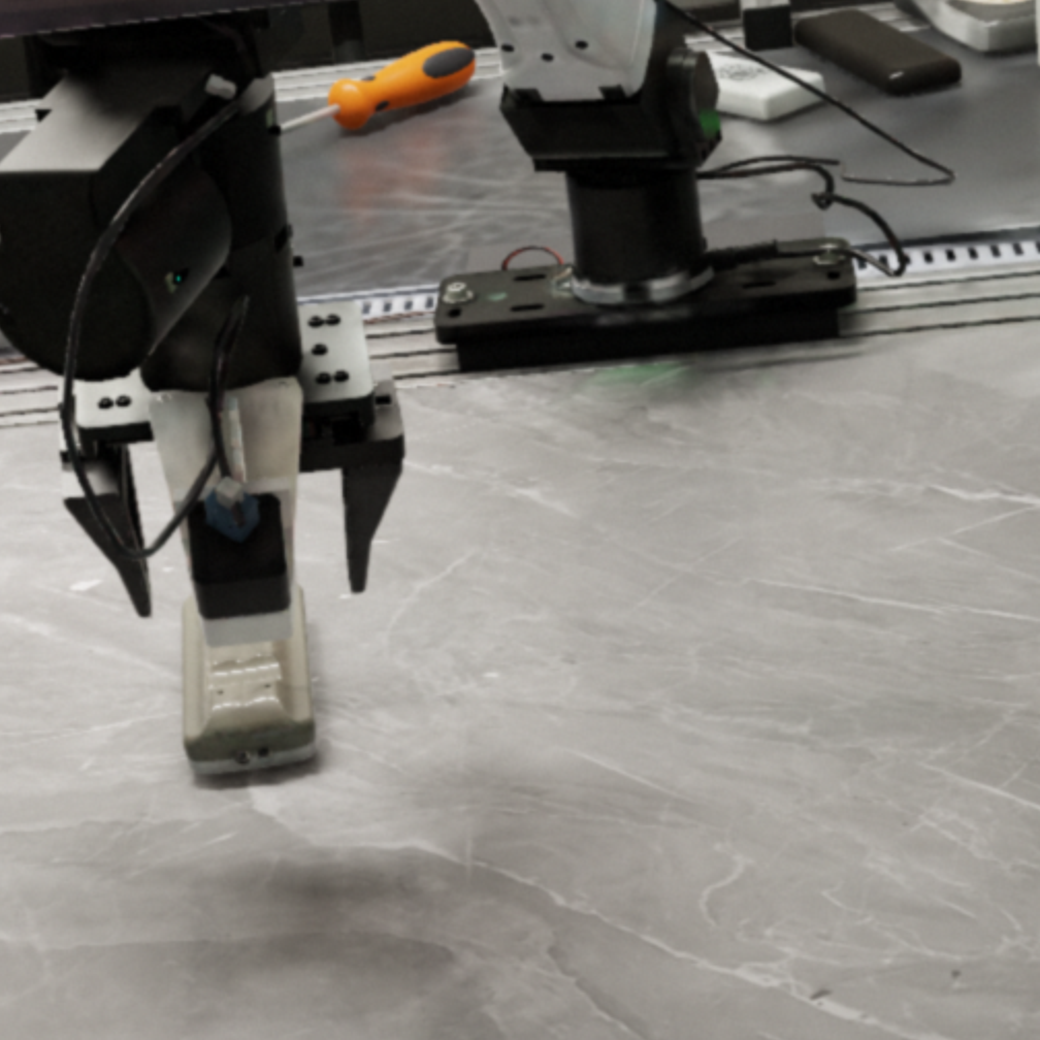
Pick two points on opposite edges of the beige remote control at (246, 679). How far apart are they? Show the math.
True span ≈ 4.9 cm
Endpoints: (181, 686), (311, 673)
Span in the image = √((311 − 181)² + (686 − 673)²) = 131 px
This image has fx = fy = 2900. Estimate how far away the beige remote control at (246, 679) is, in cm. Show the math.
Distance from the camera = focal length × true span / span in the image = 2900 × 4.9 / 131 = 108.5 cm
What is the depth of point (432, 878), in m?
0.974
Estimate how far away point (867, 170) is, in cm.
157.6
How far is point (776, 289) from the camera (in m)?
1.369
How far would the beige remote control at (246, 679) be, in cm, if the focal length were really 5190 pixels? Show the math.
Distance from the camera = focal length × true span / span in the image = 5190 × 4.9 / 131 = 194.1 cm
